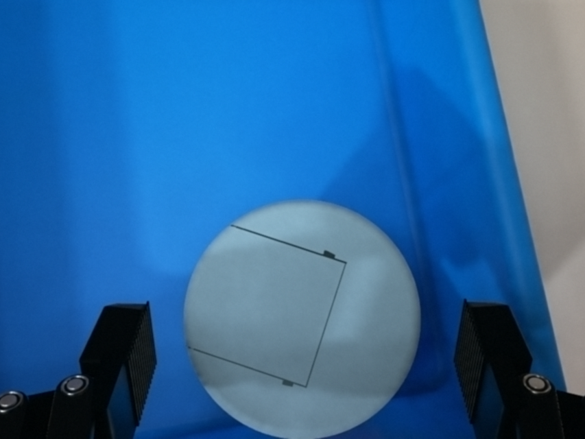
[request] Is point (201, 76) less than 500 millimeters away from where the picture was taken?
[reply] yep
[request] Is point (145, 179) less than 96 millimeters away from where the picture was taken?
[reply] nope
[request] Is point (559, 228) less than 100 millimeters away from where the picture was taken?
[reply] nope
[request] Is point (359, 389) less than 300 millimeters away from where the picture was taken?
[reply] yep
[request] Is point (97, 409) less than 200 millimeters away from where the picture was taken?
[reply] yep
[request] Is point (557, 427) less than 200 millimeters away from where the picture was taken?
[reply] yep
